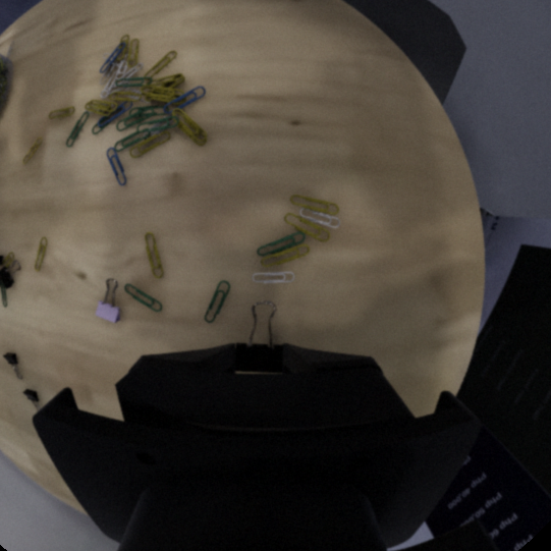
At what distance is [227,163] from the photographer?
0.558 ft

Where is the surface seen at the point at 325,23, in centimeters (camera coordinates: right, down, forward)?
(4.4, -19.8, 14.9)

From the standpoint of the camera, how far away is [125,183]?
0.17 meters

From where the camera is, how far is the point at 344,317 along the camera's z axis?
0.632 feet

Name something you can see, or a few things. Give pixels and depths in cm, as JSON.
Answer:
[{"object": "clear container", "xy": [5, 84], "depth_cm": 12.9}, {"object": "black binder clip", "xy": [256, 360], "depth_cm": 14.1}]

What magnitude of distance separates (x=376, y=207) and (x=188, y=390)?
168mm

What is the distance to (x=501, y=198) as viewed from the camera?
23.87 inches

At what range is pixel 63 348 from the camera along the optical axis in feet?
0.63

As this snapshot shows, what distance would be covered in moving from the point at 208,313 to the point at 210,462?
0.15 m

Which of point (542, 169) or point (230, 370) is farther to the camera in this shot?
point (542, 169)

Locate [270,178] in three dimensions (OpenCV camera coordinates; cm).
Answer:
(-0.3, -6.4, 17.3)

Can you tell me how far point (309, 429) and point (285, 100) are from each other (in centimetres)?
19.0

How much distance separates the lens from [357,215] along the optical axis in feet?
0.59

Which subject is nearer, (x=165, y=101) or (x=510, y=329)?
(x=165, y=101)

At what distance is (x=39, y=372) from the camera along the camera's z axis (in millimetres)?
198

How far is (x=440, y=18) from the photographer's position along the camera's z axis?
0.964 feet

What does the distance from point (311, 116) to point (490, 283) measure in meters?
0.54
